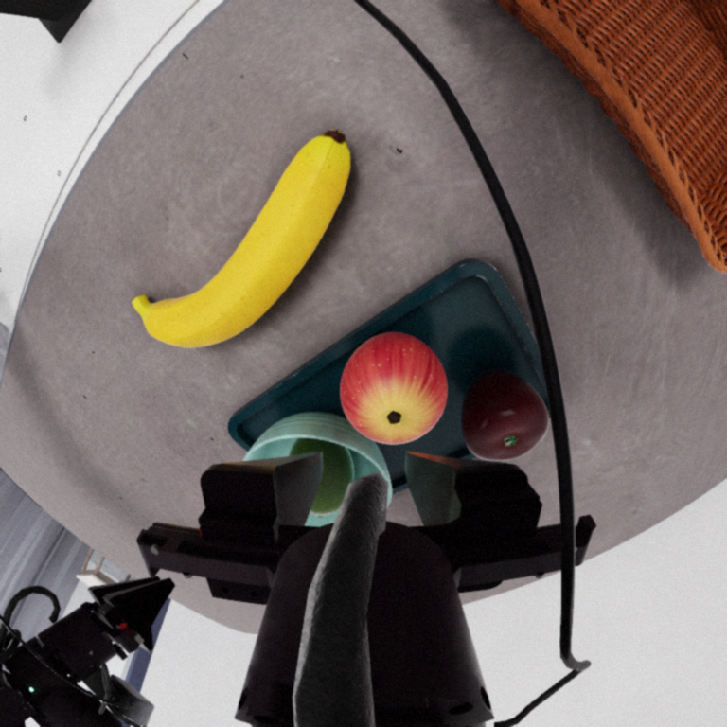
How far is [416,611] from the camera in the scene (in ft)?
0.209

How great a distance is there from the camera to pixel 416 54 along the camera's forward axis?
0.224ft

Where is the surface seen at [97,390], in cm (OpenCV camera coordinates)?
(-28.7, 2.9, 31.5)

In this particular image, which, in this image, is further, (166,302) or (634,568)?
(634,568)

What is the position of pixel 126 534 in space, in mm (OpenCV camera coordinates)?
(-420, 302, 494)

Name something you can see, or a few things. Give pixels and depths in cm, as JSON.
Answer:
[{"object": "yellow banana", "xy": [174, 324], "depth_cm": 22.6}, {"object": "red yellow fruit", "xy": [383, 385], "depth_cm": 19.9}, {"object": "dark purple fruit", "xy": [499, 409], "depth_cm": 21.6}]

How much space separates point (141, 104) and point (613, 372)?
17.03 inches

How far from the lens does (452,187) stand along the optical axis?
0.204 m

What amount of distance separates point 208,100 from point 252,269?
0.124 m

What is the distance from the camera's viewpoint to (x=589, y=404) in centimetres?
28.5

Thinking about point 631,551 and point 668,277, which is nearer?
point 668,277

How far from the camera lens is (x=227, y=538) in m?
0.115

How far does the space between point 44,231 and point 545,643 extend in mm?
834

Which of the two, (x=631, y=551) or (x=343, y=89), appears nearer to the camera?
(x=343, y=89)

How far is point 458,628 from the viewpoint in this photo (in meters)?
0.065

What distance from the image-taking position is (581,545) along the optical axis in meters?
0.104

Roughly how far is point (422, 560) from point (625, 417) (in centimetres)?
32.2

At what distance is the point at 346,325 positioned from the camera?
0.855 ft
